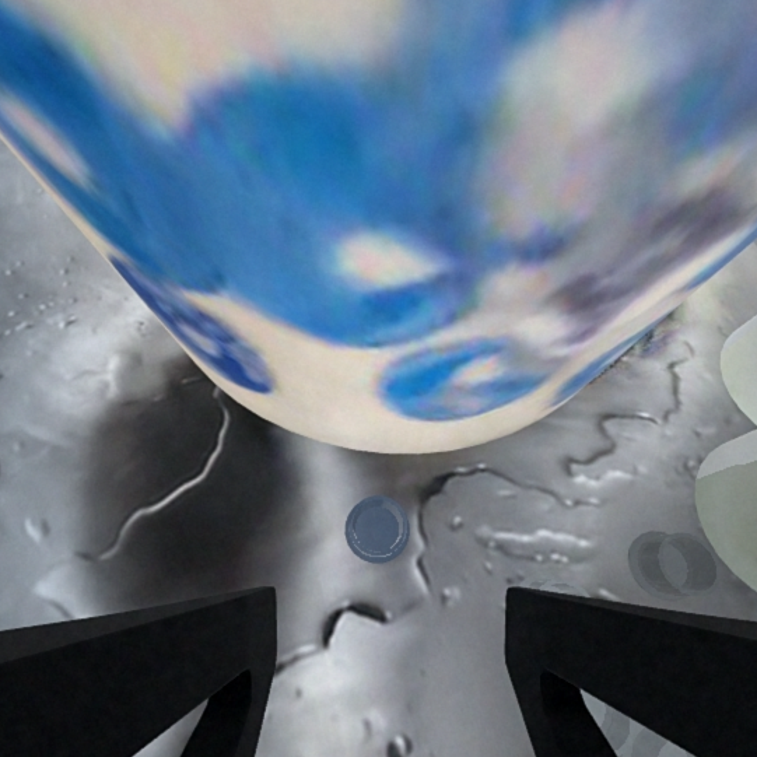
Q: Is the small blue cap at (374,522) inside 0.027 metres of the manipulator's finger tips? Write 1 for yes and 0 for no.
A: 0
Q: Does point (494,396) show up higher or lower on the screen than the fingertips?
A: Higher.
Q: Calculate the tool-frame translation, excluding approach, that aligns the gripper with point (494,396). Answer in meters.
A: 0.03 metres to the right, 0.04 metres up.
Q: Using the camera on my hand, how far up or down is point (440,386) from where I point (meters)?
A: 0.04 metres up.
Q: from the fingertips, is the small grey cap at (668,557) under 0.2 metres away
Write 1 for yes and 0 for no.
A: 1
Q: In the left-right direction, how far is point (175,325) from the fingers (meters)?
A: 0.05 metres to the left.
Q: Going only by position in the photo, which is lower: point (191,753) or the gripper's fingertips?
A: Point (191,753).
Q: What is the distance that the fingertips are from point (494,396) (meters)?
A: 0.06 metres.
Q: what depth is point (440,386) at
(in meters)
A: 0.09 metres.
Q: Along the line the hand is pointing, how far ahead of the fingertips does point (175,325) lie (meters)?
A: 0.04 metres.
